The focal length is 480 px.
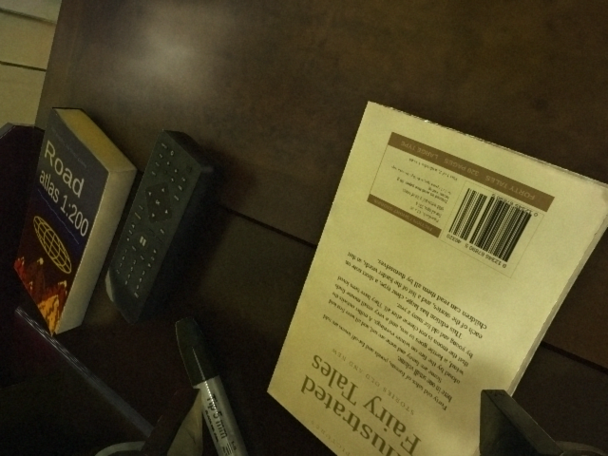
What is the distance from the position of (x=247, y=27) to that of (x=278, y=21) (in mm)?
30

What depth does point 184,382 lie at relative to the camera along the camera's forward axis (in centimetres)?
40.5

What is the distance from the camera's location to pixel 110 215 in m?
0.428

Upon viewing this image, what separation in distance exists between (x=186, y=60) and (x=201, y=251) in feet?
0.517

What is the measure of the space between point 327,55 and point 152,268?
206 millimetres

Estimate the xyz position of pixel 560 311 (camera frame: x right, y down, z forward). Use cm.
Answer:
(12.4, 4.0, 23.2)

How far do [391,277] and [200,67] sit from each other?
0.783 ft

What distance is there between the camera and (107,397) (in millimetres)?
470

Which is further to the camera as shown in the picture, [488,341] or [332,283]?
[332,283]

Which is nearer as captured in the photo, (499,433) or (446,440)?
(499,433)

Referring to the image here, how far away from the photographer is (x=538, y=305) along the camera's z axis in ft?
0.676

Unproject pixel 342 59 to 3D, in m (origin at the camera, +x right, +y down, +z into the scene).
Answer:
(0.025, -0.109, 0.310)

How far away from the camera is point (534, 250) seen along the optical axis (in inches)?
8.15

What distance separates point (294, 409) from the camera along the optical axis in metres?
0.308

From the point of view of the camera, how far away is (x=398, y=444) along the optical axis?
0.853ft

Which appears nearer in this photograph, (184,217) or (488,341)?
(488,341)

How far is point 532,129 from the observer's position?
0.244 metres
